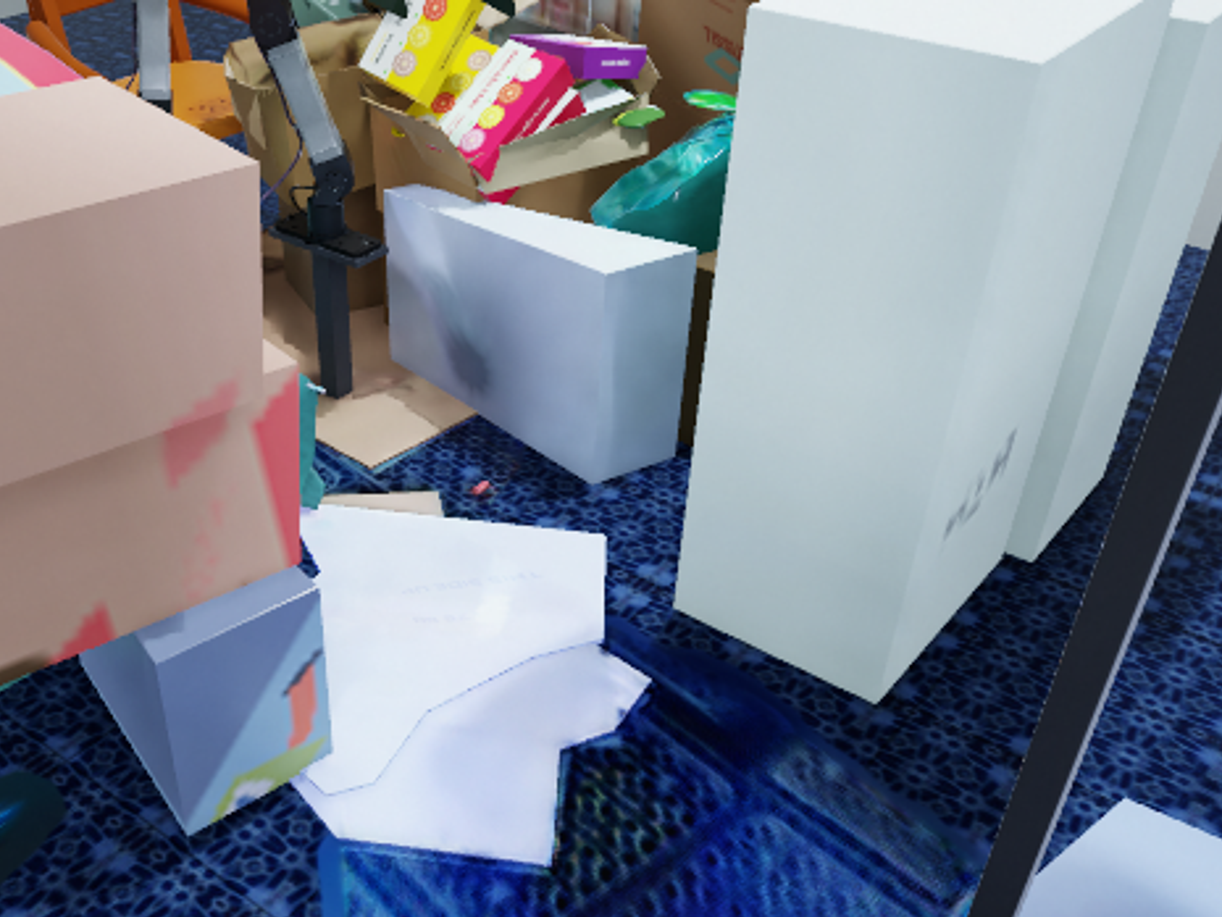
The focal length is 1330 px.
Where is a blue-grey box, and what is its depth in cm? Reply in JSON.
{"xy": [190, 671], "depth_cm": 149.3}
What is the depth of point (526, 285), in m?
2.151
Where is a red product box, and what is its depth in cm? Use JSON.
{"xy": [484, 109], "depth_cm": 225.7}
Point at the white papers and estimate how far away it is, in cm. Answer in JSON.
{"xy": [503, 734], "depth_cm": 175.9}
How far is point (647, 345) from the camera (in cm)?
211.7
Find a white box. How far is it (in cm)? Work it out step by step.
Position in the image: (508, 277)
Endpoints: (505, 430), (553, 215)
Span in pixels = sqrt((553 - 505)^2 + (430 - 215)^2) = 220 px
Real span: about 38.3 cm
Depth = focal length * real span / span in pixels = 1330 * 38.3 / 220 = 231.5 cm
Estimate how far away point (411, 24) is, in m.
2.270
